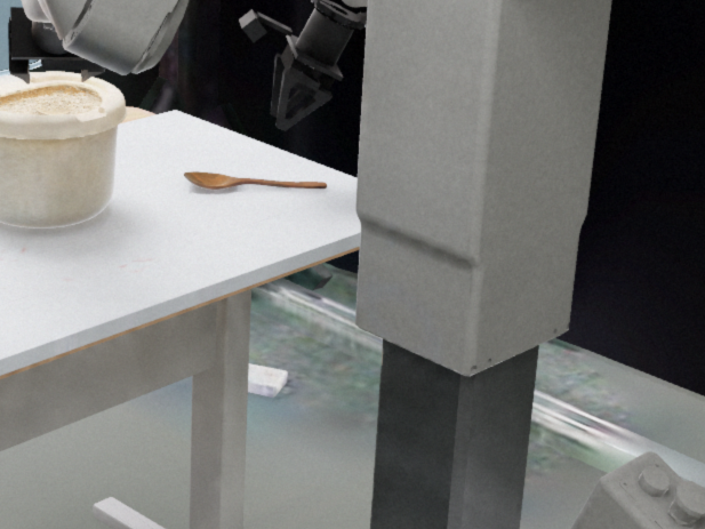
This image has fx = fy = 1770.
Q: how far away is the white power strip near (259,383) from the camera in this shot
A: It's about 3.23m away.
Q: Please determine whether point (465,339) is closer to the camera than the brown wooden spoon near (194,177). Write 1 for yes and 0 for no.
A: 1
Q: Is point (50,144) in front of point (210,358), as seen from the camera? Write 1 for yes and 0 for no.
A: 1
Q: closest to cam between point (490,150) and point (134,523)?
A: It looks like point (490,150) is nearer.
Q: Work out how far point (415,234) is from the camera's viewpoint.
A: About 1.68m.
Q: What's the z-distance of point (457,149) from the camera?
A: It's 1.62m away.
